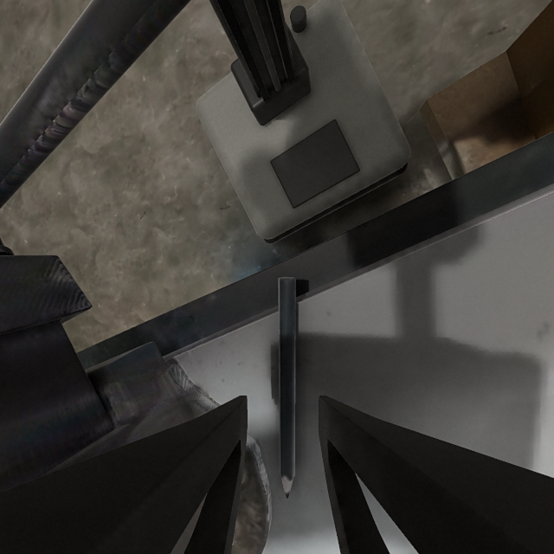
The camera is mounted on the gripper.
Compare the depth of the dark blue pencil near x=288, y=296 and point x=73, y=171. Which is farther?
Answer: In terms of distance to the camera, between the dark blue pencil near x=288, y=296 and point x=73, y=171 the larger belongs to point x=73, y=171.
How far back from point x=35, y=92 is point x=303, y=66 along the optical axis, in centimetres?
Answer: The front-to-back separation from point x=35, y=92 back to point x=303, y=66 is 46.2 cm.
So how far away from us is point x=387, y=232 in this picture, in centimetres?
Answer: Relative to the camera, point x=387, y=232 sits at a depth of 10.8 cm.
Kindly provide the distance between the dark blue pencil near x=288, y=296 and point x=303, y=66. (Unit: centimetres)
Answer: The distance from the dark blue pencil near x=288, y=296 to point x=303, y=66 is 65.3 cm.
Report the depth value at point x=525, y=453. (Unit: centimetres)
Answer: Measured from the camera, point x=525, y=453 is 9.2 cm away.
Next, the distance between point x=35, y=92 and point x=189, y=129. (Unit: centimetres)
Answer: A straight line from point x=35, y=92 to point x=189, y=129 would be 101.5 cm long.
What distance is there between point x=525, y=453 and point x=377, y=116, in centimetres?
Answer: Straight-line distance, point x=525, y=453 to point x=377, y=116: 69.8 cm.
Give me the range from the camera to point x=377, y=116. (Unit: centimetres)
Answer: Along the camera's viewing axis, point x=377, y=116 is 58.2 cm out.
